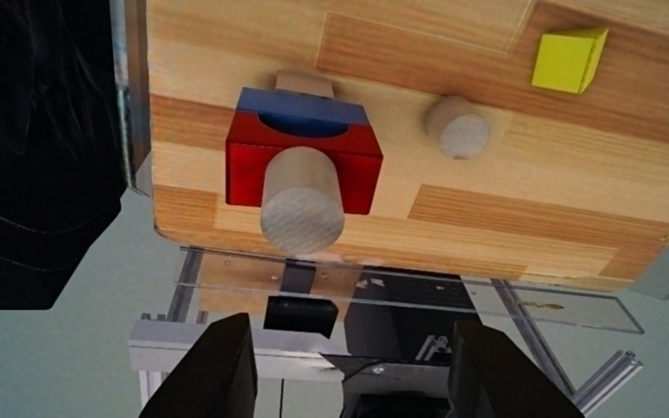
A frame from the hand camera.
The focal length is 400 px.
Input: For the log: distance between the spot at (29, 185) and the wooden block at pixel (320, 90)?
[A] 71 mm
[B] 450 mm
[C] 243 mm
[D] 131 mm
Output: [C] 243 mm
Input: For the log: distance between the yellow triangle block at pixel (564, 70) and the wooden cylinder at pixel (296, 171)?
[A] 175 mm
[B] 454 mm
[C] 731 mm
[D] 282 mm
Output: [A] 175 mm
Input: For the log: distance between the red arch at pixel (355, 186) and the spot at (446, 34)?
[A] 165 mm
[B] 243 mm
[C] 112 mm
Output: [C] 112 mm
Input: For the log: distance between the spot at (372, 91) and the spot at (502, 196)?
[A] 125 mm
[B] 84 mm
Output: [A] 125 mm
Input: For the log: distance between the spot at (521, 177) and the spot at (530, 149)?
[A] 21 mm
[B] 11 mm
[C] 6 mm
Output: [A] 21 mm
